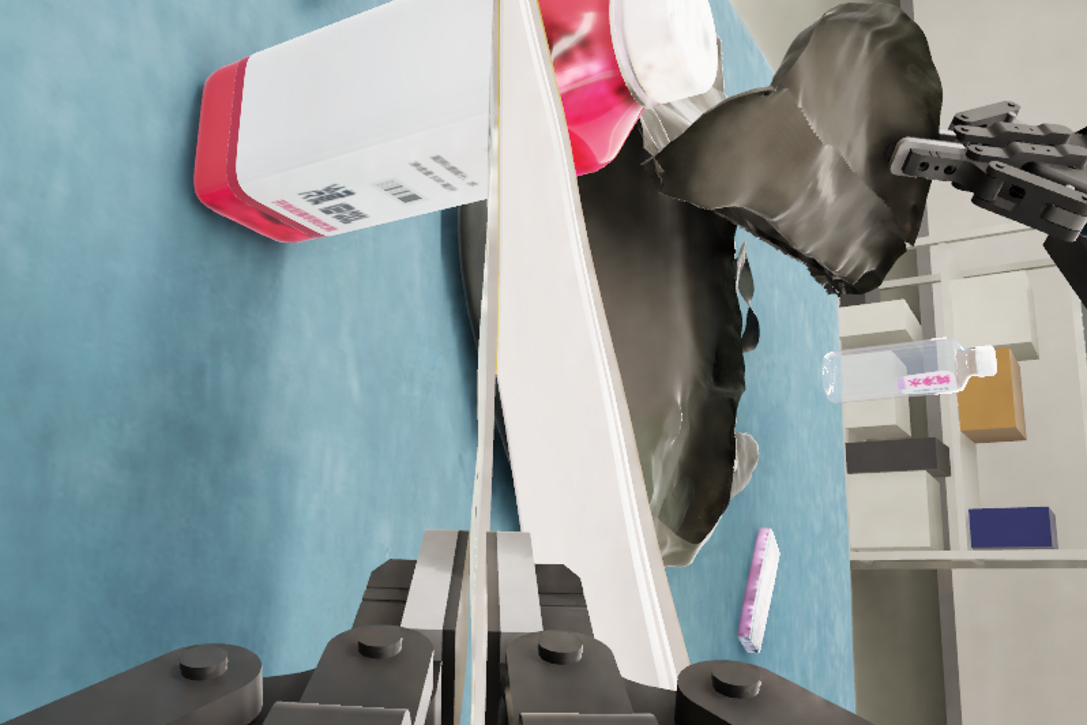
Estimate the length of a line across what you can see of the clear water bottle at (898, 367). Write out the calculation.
Physical span ~ 5.8 cm
Endpoints: (896, 343), (902, 397)
Span in pixels = sqrt((902 - 896)**2 + (397 - 343)**2) = 54 px
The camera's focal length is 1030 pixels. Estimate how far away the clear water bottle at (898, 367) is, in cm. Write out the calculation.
Depth = focal length * physical span / span in pixels = 1030 * 5.8 / 54 = 110.6 cm
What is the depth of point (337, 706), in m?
0.09
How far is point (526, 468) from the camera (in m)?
0.30
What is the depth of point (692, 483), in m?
0.76
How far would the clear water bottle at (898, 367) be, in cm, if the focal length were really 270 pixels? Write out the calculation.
Depth = focal length * physical span / span in pixels = 270 * 5.8 / 54 = 29.0 cm
